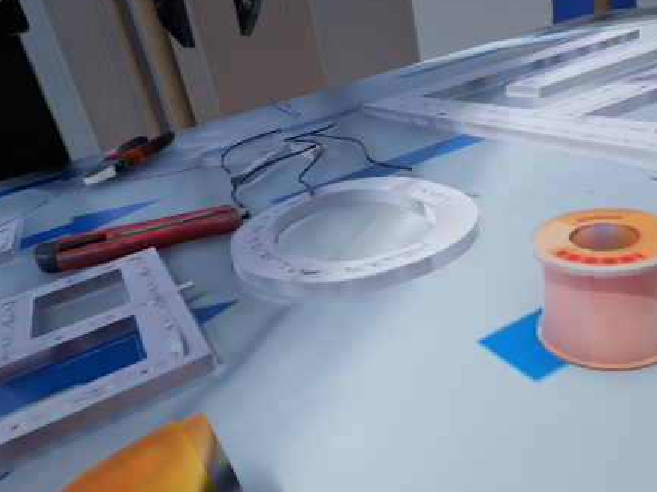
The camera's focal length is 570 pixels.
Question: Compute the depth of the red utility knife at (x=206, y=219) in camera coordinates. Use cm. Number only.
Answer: 37.4

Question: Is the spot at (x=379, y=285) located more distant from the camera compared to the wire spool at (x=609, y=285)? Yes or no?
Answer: yes

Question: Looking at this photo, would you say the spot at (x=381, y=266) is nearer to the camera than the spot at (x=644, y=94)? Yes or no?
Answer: yes

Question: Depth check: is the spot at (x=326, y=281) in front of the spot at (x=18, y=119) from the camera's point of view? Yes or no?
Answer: yes

